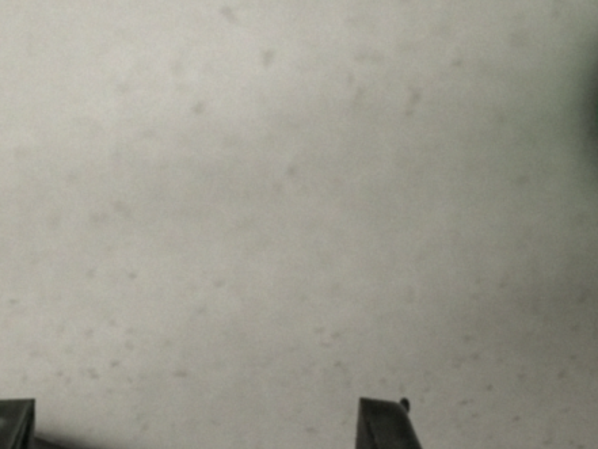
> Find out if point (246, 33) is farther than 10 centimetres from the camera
Yes.
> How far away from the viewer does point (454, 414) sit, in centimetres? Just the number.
29.4
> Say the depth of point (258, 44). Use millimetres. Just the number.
252
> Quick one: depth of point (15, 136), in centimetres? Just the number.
24.8
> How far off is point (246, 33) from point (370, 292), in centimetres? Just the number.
7.9
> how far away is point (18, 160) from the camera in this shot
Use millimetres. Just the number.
250
